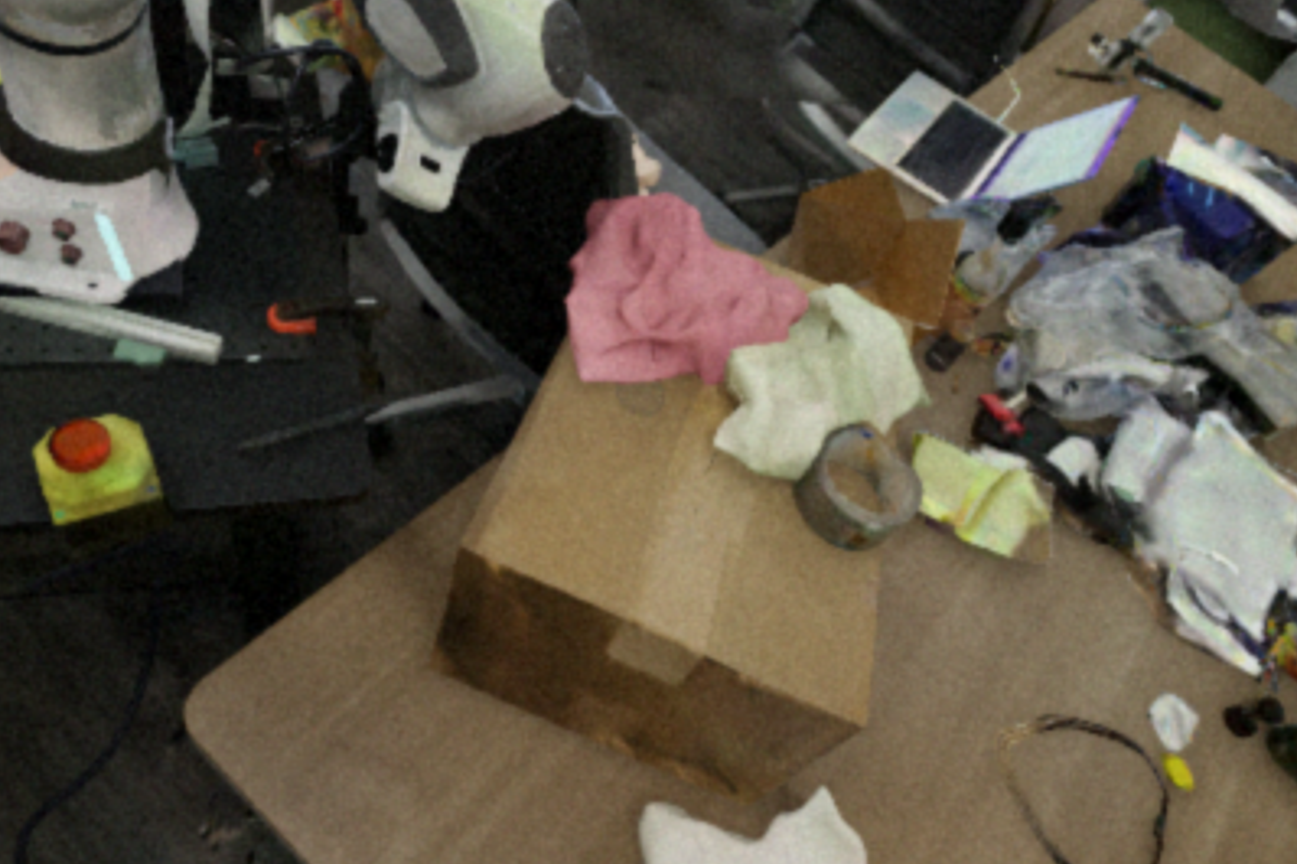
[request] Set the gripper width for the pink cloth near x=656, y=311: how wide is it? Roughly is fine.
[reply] About 22 centimetres
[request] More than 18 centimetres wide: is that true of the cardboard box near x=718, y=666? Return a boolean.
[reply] True
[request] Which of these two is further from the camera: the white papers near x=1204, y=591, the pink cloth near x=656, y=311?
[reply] The white papers
